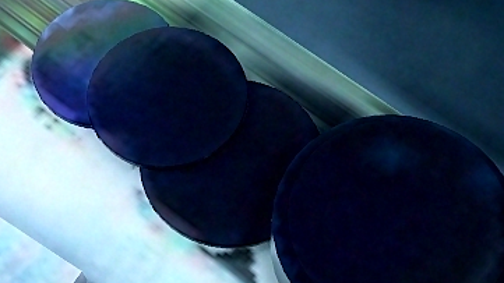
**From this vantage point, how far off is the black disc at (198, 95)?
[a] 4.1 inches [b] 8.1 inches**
[b] 8.1 inches

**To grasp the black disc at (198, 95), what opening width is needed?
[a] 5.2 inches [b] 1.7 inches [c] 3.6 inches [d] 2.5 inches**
[b] 1.7 inches

